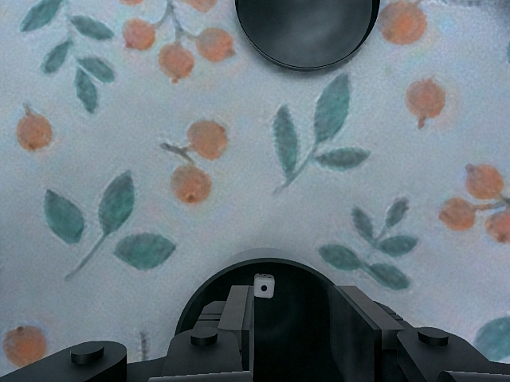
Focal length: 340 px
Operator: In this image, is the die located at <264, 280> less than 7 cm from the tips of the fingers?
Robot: Nope
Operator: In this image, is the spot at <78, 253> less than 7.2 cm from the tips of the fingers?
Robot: Nope
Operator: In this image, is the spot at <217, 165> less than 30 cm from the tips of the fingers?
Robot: Yep
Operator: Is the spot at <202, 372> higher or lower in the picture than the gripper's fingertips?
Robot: Lower
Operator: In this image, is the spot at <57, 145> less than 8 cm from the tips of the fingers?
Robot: Nope
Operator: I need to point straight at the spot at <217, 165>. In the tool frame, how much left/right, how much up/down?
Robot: Left: 3.5 cm, then up: 5.6 cm
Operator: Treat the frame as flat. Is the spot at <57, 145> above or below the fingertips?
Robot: Above
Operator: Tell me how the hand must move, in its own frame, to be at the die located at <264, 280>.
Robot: Left: 0.6 cm, then down: 1.1 cm, then forward: 9.4 cm
